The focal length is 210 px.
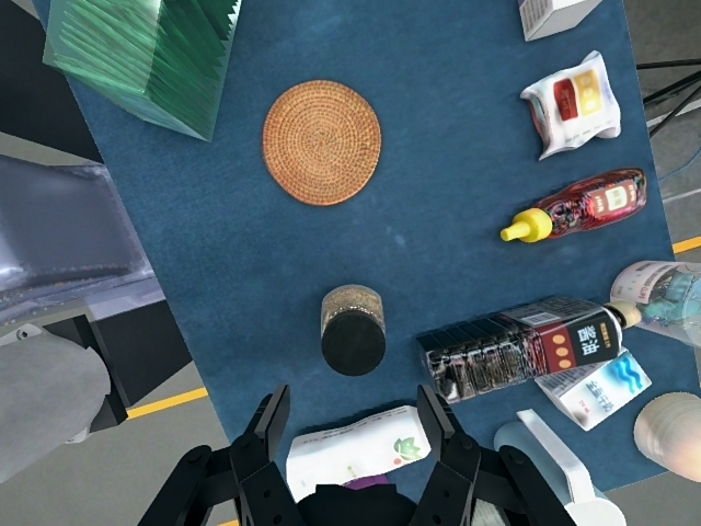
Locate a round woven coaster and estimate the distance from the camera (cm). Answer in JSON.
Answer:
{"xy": [334, 150], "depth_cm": 28.2}

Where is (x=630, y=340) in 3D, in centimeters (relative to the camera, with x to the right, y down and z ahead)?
(40.9, 11.3, 31.1)

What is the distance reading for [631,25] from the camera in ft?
3.014

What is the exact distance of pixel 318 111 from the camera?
0.911 ft

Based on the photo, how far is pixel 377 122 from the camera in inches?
10.94

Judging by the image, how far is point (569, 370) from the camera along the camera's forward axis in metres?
0.294

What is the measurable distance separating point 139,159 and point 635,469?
2.837ft

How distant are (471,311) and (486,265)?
6.9 cm

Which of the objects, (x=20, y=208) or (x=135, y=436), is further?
(x=135, y=436)

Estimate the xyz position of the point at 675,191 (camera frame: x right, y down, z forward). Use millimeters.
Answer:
(1505, -333, 987)

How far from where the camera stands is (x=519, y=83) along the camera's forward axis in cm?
27.7

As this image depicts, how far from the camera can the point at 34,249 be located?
306mm

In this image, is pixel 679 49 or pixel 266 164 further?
pixel 679 49

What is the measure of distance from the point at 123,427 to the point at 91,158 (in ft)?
4.588

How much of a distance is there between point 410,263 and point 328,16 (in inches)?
13.15

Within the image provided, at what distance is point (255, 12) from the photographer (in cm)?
27.0

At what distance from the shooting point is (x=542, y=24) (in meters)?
0.249
